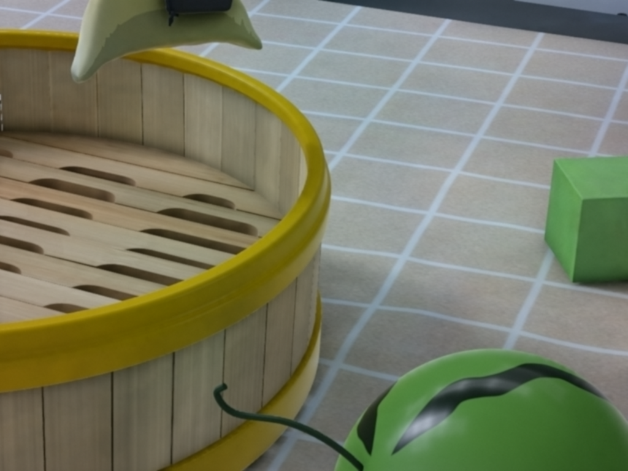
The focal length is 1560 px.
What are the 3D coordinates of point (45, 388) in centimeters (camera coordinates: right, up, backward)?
(-6.4, -3.6, -37.0)

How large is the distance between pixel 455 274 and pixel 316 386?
3.47 inches

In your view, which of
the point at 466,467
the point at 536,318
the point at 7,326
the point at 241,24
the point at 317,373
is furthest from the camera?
the point at 536,318

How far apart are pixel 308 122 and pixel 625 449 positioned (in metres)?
0.18

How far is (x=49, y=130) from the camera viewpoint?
1.846 ft

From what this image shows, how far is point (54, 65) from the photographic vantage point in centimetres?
55.0

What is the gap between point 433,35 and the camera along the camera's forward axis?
2.490 feet

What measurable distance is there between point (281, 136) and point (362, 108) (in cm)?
17.5

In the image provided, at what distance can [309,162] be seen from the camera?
1.486 feet

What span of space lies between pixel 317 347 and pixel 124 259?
0.07m

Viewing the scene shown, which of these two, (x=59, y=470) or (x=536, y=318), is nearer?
(x=59, y=470)

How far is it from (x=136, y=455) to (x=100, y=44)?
112mm

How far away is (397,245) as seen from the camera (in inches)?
21.79

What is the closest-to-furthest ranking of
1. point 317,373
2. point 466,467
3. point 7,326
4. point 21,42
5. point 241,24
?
point 466,467, point 7,326, point 241,24, point 317,373, point 21,42

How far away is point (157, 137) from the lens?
0.55m

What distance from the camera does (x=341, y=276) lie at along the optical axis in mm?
532

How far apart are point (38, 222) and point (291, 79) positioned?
22.4 cm

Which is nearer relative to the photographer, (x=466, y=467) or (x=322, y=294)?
(x=466, y=467)

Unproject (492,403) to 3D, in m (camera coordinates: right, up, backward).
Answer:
(0.037, -0.035, -0.324)

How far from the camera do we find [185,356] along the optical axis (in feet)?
1.28

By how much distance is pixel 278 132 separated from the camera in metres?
0.50

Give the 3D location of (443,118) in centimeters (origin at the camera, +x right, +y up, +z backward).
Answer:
(5.5, 4.9, -66.2)

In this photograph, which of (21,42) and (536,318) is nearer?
(536,318)
